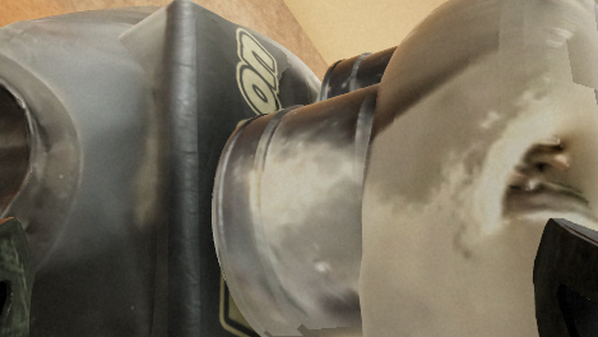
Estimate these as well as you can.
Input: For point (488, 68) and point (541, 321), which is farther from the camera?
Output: point (488, 68)
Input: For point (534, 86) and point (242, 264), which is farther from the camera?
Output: point (242, 264)
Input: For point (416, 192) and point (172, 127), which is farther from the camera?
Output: point (172, 127)
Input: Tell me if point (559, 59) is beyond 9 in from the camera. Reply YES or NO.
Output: NO
